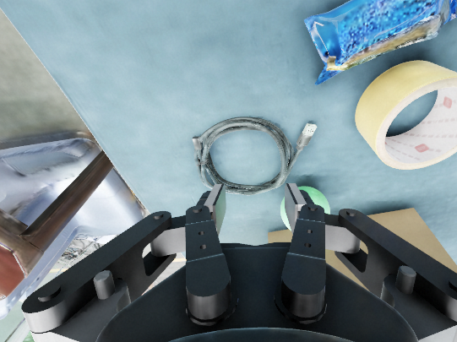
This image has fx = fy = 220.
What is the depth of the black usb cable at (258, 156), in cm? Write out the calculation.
Real span ≈ 12.3 cm
Edges: (194, 149), (295, 161)
Span in pixels = √((295 − 194)² + (161 − 149)²) = 102 px
Depth = focal length × real span / span in pixels = 220 × 12.3 / 102 = 26.5 cm
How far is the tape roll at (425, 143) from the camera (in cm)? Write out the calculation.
Real span ≈ 10.1 cm
Edges: (390, 68), (455, 152)
Span in pixels = √((455 − 390)² + (152 − 68)²) = 106 px
Depth = focal length × real span / span in pixels = 220 × 10.1 / 106 = 21.0 cm
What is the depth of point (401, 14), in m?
0.153
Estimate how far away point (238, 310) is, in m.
0.061
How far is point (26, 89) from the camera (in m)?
0.953
